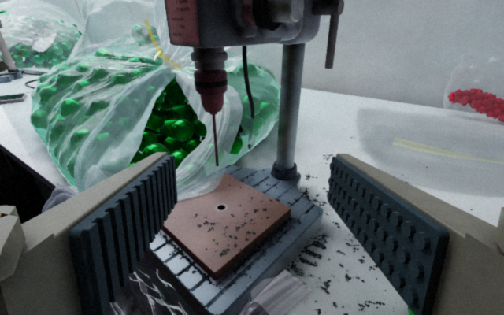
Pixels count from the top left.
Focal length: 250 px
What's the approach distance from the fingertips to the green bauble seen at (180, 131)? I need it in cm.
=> 31
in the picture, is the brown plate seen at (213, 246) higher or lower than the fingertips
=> Lower.
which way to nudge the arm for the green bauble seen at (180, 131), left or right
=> left
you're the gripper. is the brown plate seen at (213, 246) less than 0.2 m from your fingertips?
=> Yep.
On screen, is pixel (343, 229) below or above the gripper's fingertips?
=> Below.
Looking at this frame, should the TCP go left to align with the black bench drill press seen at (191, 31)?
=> Yep.
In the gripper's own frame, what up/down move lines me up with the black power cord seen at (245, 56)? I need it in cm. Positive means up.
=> 8
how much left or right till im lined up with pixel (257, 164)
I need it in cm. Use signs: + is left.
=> -2
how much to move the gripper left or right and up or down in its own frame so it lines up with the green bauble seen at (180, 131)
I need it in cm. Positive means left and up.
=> (11, -3)
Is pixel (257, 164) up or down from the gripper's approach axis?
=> down
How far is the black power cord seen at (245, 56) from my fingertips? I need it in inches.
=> 11
